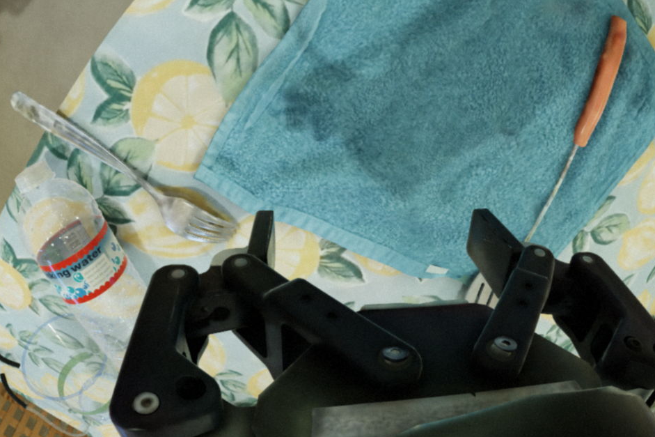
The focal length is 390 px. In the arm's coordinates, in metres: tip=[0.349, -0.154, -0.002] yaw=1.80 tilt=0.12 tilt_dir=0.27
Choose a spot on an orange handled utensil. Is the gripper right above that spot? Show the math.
Orange handled utensil: at (585, 119)
Going straight down, the gripper lands at: (347, 140)
Error right in the image: about 0.181 m
Error up in the image: about 0.028 m
Image right, in the arm's axes = (cos(yaw), sin(yaw)) = (cos(1.80), sin(1.80)) = (-0.227, 0.974)
Image up, in the arm's axes = (-sin(yaw), cos(yaw)) = (-0.974, -0.227)
Move = error right * image right + error up * image up = 0.181 * (-0.227, 0.974) + 0.028 * (-0.974, -0.227) = (-0.068, 0.170) m
New position = tip + move = (0.349, -0.154) + (-0.068, 0.170) = (0.281, 0.016) m
Length of the move = sqrt((-0.068)^2 + 0.170^2) = 0.183 m
Lined up (within 0.02 m)? 0.183 >= 0.02, so no
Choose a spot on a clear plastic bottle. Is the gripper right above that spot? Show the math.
Clear plastic bottle: at (104, 293)
Going straight down, the gripper lands at: (347, 140)
Error right in the image: about -0.173 m
Error up in the image: about -0.091 m
Image right, in the arm's axes = (cos(yaw), sin(yaw)) = (cos(1.80), sin(1.80)) = (-0.227, 0.974)
Image up, in the arm's axes = (-sin(yaw), cos(yaw)) = (-0.974, -0.227)
Move = error right * image right + error up * image up = -0.173 * (-0.227, 0.974) + (-0.091) * (-0.974, -0.227) = (0.128, -0.148) m
New position = tip + move = (0.349, -0.154) + (0.128, -0.148) = (0.477, -0.302) m
Length of the move = sqrt(0.128^2 + (-0.148)^2) = 0.196 m
Lined up (within 0.02 m)? 0.196 >= 0.02, so no
